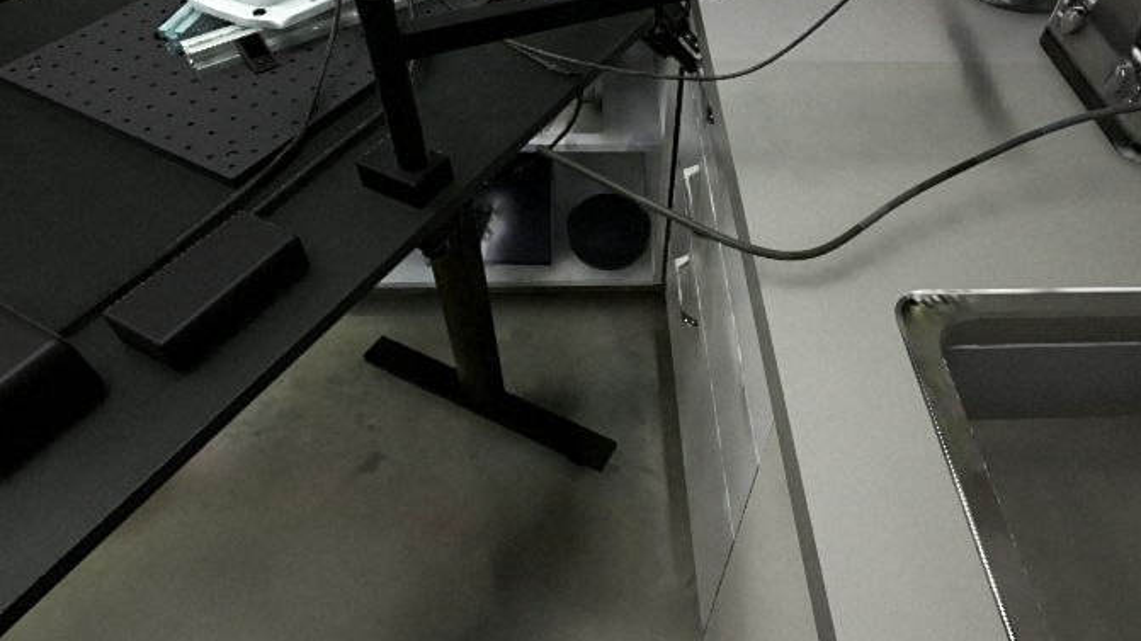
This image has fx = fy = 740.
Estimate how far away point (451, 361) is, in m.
1.752
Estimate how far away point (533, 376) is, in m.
1.737
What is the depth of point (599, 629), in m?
1.389
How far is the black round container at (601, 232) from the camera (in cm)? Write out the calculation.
Physical span ≈ 19.8 cm
Opposite edges: (566, 232), (651, 232)
Span in pixels = 651 − 566 = 85 px
Distance from the camera = focal length × physical span ÷ span in pixels = 740 × 19.8 ÷ 85 = 172.4 cm
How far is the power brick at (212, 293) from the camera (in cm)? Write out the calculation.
Physical span ≈ 6.8 cm
Opposite edges: (182, 253), (236, 325)
Span in pixels = √((236 − 182)² + (325 − 253)²) = 90 px
Distance from the camera = focal length × physical span ÷ span in pixels = 740 × 6.8 ÷ 90 = 55.9 cm
